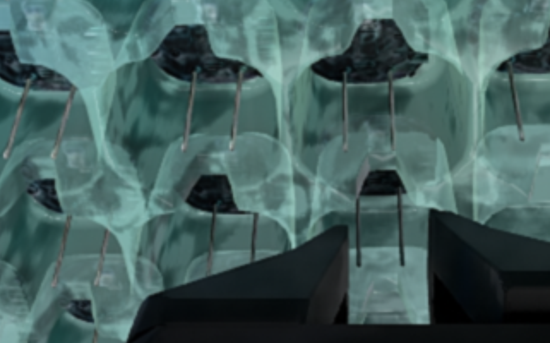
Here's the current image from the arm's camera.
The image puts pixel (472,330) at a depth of 10.7 cm.
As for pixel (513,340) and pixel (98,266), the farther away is pixel (98,266).
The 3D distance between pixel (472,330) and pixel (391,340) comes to 0.9 cm.
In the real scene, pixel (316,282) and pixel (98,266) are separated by 8.8 cm, point to point.
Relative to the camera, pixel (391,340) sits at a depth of 10.7 cm.
